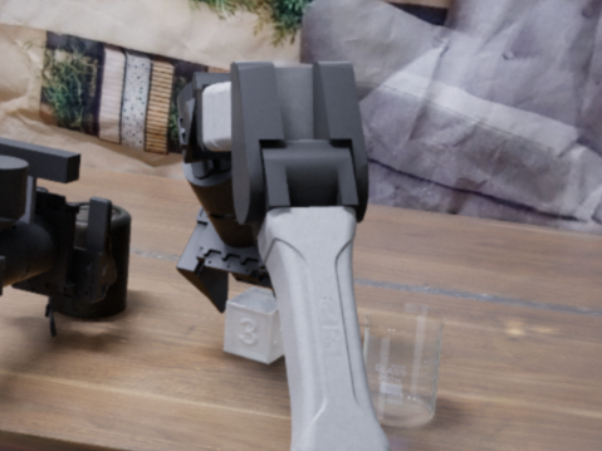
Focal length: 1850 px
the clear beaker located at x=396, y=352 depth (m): 1.6
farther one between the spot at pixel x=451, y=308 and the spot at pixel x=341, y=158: spot at pixel x=451, y=308
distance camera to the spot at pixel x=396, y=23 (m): 2.2
